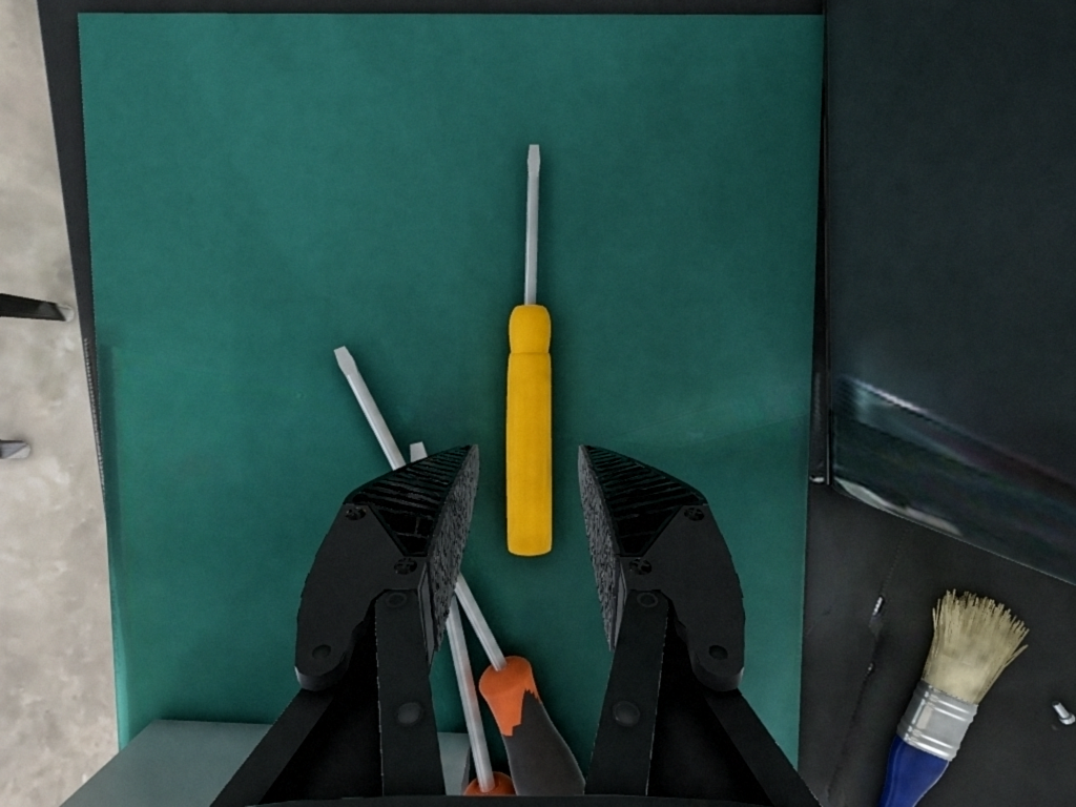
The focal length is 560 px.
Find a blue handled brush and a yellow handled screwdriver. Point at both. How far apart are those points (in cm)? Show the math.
Blue handled brush: pixel (943, 706), depth ≈ 24.2 cm
Yellow handled screwdriver: pixel (531, 349), depth ≈ 22.4 cm
Difference across the image ≈ 23.5 cm
Depth difference = 24.2 − 22.4 = 1.8 cm
Distance = √(difference across the image² + depth difference²) = √(23.5² + 1.8²) = 23.6 cm
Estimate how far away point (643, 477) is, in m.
0.152
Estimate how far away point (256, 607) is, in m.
0.246
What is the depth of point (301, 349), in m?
0.241
